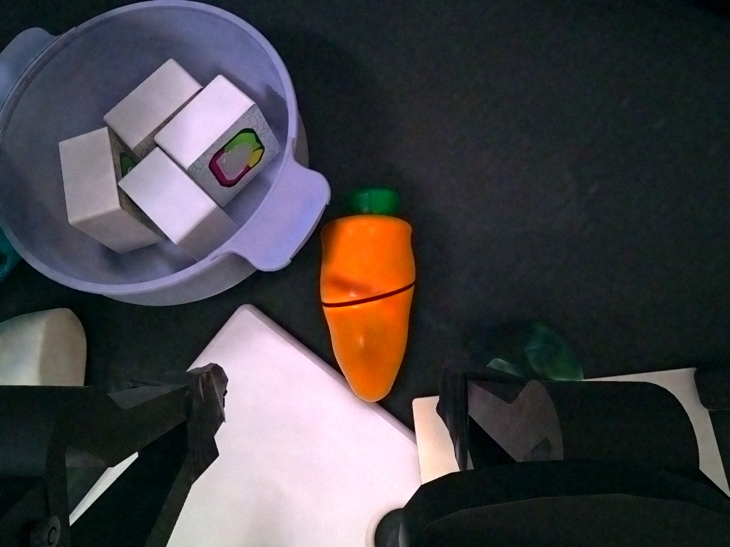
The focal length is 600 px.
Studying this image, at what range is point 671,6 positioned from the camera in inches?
10.59

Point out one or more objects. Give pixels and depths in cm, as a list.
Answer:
- white rectangular block (179, 221): 22.0 cm

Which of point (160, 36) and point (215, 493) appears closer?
point (215, 493)

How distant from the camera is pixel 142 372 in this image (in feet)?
0.83

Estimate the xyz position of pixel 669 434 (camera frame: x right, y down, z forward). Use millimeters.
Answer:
(43, 23, 84)

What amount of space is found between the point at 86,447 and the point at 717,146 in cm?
25.5

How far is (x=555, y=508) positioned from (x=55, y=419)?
7.0cm

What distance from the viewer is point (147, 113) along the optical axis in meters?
0.24

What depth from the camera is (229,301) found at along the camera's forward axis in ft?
0.84

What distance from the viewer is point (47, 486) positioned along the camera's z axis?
3.32 inches

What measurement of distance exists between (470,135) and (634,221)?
77 mm

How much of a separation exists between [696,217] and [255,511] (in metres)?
0.21

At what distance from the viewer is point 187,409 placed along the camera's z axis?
0.13m

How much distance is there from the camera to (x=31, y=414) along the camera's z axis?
0.284ft

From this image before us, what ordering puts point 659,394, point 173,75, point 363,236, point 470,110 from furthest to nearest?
point 470,110 > point 173,75 > point 363,236 > point 659,394

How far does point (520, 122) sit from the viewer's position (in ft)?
0.86

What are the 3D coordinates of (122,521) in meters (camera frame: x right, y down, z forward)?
(-0.048, 0.049, 0.119)

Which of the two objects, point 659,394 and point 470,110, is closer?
point 659,394
